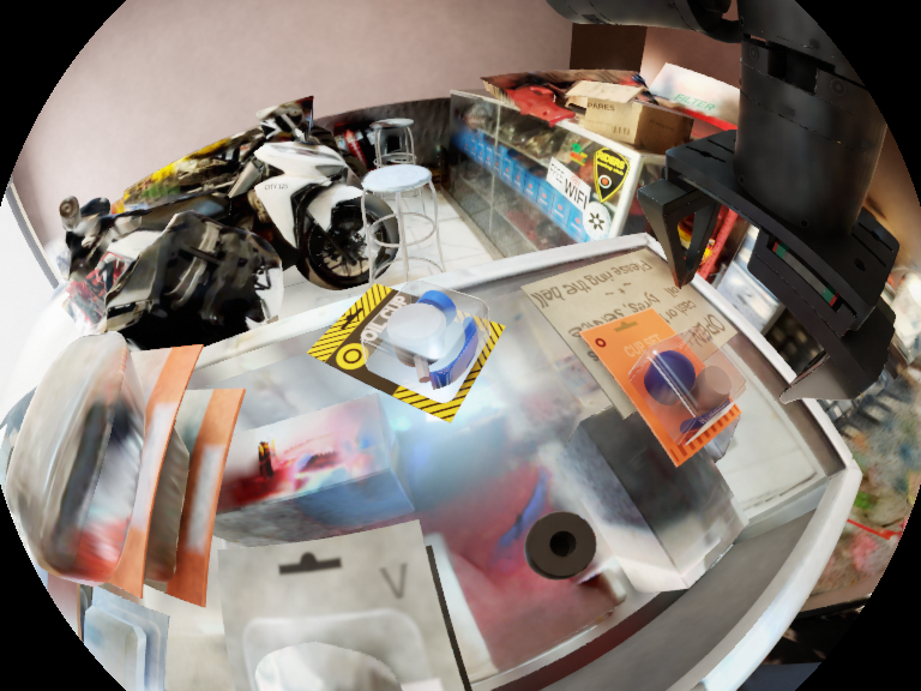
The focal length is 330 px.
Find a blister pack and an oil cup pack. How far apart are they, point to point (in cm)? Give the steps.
Blister pack: at (127, 401), depth ≈ 9.5 cm
Oil cup pack: at (408, 364), depth ≈ 18.4 cm
Difference across the image ≈ 12.4 cm
Depth difference = 18.4 − 9.5 = 8.9 cm
Distance = √(difference across the image² + depth difference²) = √(12.4² + 8.9²) = 15.3 cm
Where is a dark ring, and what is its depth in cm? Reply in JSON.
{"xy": [557, 540], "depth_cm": 14.1}
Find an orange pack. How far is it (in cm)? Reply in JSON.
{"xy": [675, 404], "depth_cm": 16.8}
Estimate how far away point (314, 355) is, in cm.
22.1
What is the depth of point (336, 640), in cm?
7.6
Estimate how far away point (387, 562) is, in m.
0.097
